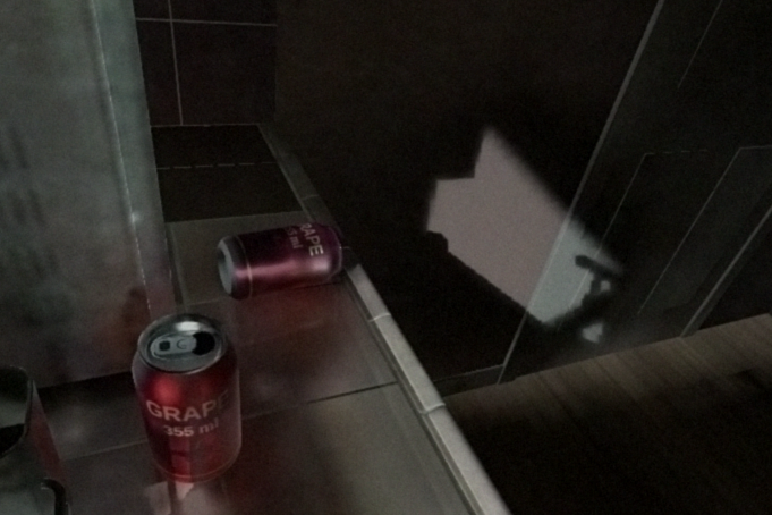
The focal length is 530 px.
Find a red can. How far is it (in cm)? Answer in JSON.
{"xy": [209, 442], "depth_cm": 36.1}
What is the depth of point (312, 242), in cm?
54.4
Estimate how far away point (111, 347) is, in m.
0.414
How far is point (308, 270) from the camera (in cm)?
54.6
